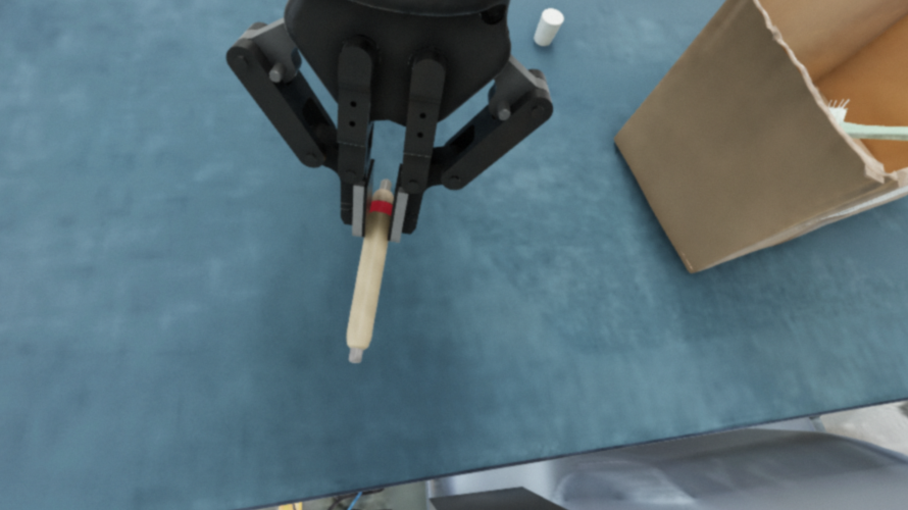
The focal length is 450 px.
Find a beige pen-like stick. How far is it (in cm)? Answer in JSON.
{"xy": [375, 224], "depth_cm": 23.8}
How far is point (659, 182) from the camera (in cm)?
34.9
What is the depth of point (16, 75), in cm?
35.6
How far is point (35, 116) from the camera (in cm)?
34.3
